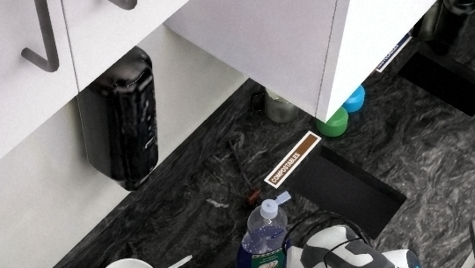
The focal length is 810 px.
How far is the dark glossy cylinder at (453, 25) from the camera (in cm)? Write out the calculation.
Actual size ≈ 6.7 cm
Opposite edges: (438, 21), (464, 29)
Size in the image = √((464 − 438)² + (29 − 21)²) = 27 px
Distance from the camera = focal length × actual size / size in the image = 810 × 6.7 / 27 = 201.0 cm
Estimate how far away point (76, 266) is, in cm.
153.4
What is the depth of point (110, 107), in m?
1.174
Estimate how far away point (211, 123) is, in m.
1.711
